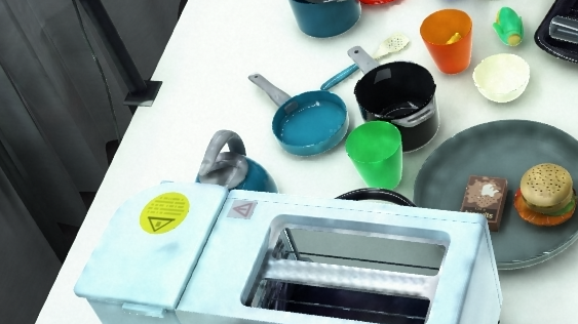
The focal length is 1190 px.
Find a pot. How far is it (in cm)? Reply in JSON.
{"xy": [406, 108], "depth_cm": 176.8}
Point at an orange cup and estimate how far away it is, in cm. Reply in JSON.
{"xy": [441, 23], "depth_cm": 180.6}
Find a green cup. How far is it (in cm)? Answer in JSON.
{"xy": [373, 139], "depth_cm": 166.8}
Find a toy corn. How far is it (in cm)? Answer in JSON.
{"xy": [504, 27], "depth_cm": 180.3}
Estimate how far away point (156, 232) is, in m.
1.402
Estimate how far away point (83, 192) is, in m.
2.847
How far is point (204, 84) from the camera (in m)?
1.885
